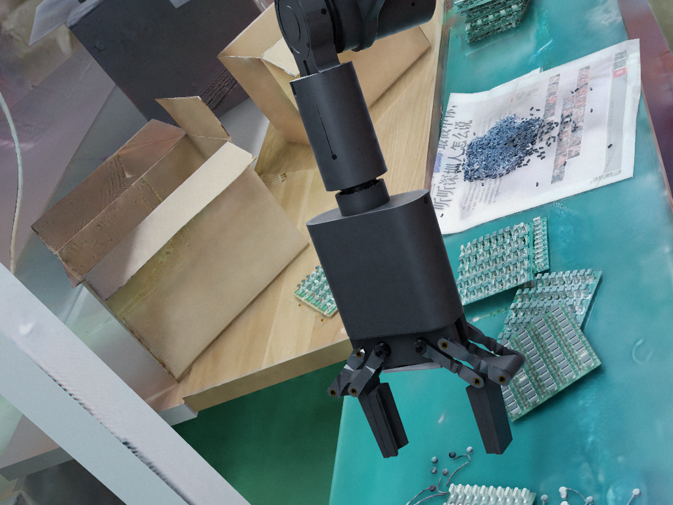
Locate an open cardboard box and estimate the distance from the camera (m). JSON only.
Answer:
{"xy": [194, 202], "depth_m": 1.053}

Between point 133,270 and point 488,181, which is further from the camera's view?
point 488,181

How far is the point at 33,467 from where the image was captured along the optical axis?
1214 mm

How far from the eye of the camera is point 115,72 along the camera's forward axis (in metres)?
1.650

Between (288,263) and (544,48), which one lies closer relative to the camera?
(288,263)

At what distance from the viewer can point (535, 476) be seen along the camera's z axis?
76.2cm

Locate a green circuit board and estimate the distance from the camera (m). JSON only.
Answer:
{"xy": [512, 252], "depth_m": 0.949}

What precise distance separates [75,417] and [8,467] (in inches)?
27.19

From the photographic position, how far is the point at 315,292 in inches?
42.86

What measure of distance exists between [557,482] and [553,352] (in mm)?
123

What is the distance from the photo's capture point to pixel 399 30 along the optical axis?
690mm

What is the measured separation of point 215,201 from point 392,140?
0.901 feet

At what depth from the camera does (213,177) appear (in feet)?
3.509

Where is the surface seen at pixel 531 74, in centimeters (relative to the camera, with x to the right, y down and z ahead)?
(24.7, -22.6, 123.4)

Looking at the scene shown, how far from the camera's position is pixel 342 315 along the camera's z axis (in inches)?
28.53

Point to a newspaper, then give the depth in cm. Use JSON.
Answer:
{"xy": [593, 168], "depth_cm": 101.2}

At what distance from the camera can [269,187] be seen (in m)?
1.373

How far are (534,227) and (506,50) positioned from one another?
1.408ft

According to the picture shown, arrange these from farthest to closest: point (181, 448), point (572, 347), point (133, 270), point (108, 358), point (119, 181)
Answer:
point (108, 358) → point (119, 181) → point (133, 270) → point (572, 347) → point (181, 448)

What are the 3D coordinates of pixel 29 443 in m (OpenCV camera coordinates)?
(-0.388, 0.242, 1.230)
